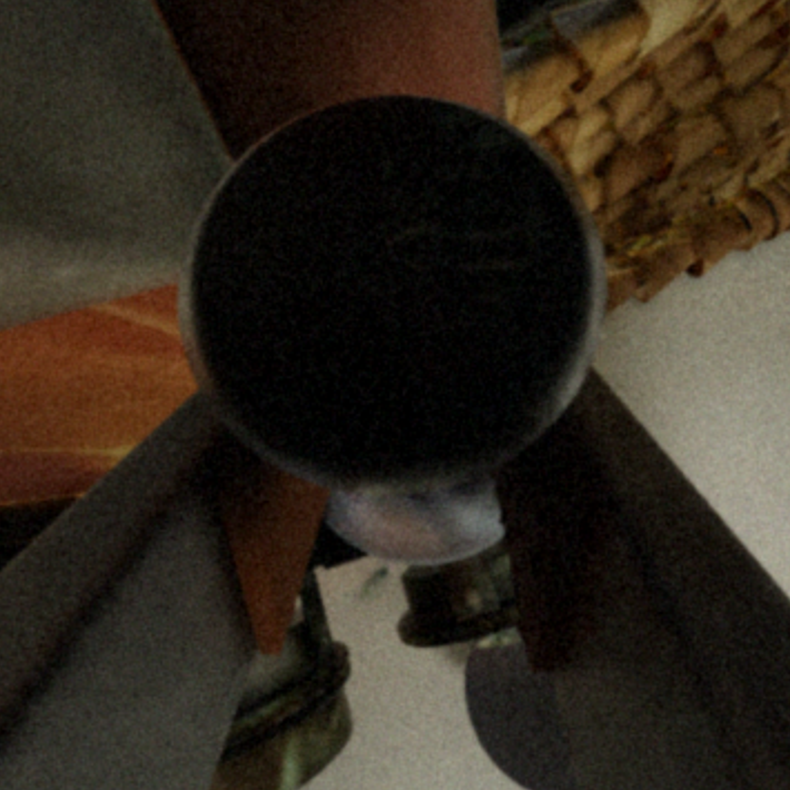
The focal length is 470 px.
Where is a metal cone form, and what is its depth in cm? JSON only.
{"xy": [468, 297], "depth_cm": 2.3}
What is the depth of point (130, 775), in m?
0.03
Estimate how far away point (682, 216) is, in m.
0.69
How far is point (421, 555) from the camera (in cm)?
10.6
